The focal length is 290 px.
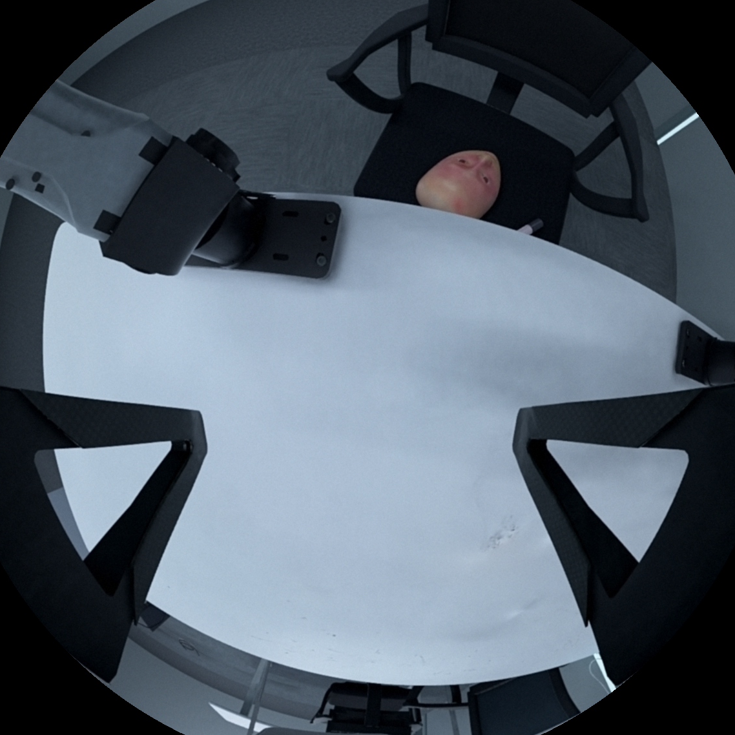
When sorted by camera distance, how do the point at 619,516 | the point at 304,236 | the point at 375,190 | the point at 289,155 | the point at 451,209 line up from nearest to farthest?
the point at 304,236
the point at 619,516
the point at 451,209
the point at 375,190
the point at 289,155

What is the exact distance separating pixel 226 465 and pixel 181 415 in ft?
0.83

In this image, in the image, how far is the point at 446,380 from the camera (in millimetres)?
241

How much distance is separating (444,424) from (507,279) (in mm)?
141

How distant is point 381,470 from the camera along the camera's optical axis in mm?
257

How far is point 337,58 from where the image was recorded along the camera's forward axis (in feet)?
2.75

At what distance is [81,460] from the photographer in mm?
315

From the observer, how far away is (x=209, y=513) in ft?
0.94

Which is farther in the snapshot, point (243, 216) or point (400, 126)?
point (400, 126)

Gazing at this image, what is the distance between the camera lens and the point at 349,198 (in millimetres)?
225

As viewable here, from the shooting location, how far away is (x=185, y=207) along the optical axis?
0.357ft

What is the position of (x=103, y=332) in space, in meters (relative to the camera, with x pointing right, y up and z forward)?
(-0.358, 0.044, 0.270)

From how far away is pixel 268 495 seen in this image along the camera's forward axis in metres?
0.27

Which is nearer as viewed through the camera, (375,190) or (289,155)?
(375,190)

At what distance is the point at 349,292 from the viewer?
0.24 m

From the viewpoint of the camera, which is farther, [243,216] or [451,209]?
[451,209]

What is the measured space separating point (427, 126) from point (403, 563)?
78.3cm

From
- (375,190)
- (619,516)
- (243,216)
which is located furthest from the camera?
(375,190)

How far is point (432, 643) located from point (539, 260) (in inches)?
21.49

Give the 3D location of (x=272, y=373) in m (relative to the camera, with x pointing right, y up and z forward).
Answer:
(-0.087, -0.006, 0.253)

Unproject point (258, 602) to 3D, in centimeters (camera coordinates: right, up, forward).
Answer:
(-16.2, -35.9, 30.9)

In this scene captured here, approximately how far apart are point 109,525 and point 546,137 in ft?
4.18

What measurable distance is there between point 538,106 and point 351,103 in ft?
3.04
